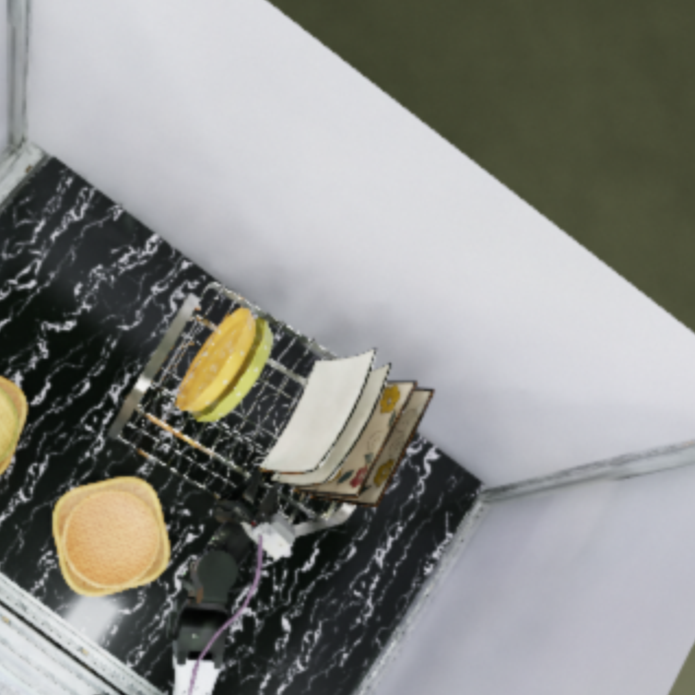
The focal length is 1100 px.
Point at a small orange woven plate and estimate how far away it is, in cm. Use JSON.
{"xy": [101, 543], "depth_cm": 204.4}
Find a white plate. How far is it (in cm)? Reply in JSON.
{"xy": [326, 420], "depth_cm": 175.2}
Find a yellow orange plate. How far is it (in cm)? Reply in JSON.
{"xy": [226, 350], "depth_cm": 179.1}
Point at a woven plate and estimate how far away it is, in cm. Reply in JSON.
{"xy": [149, 499], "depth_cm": 208.2}
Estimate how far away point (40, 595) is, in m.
2.014
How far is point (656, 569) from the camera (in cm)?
149.6
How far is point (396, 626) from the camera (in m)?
2.156
